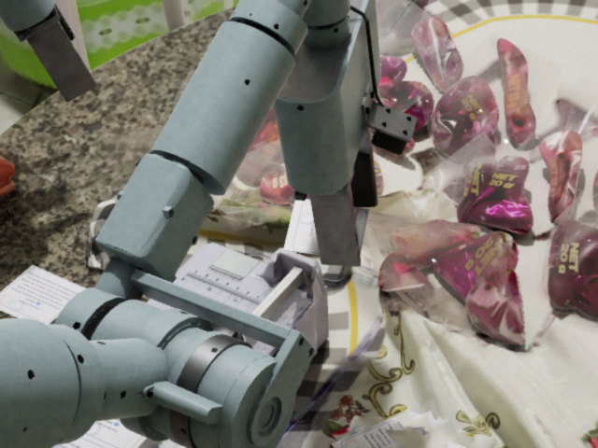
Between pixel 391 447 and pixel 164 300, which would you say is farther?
pixel 391 447

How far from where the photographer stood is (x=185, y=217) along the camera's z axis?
4.070ft

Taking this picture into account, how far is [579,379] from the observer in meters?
1.595

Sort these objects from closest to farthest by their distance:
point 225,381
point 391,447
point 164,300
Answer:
point 225,381 → point 164,300 → point 391,447

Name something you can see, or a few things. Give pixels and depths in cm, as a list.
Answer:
- printed card [371, 436]: 156.0 cm

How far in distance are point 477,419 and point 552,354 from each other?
0.312 feet

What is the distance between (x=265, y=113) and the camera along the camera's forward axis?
1.266 metres

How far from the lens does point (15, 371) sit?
1.020 m

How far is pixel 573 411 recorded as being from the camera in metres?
1.567

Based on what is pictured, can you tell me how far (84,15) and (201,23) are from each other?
1.030m

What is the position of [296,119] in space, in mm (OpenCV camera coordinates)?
(-2, -71, 1372)

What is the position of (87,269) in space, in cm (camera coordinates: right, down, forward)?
(-18.1, 3.9, 174.1)

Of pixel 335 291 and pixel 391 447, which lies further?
pixel 335 291

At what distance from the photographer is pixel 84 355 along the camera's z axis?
3.552 feet

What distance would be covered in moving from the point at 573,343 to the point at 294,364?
505mm

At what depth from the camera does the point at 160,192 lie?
4.037 ft

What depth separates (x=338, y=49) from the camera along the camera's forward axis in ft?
4.606

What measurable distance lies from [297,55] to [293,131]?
0.058 metres
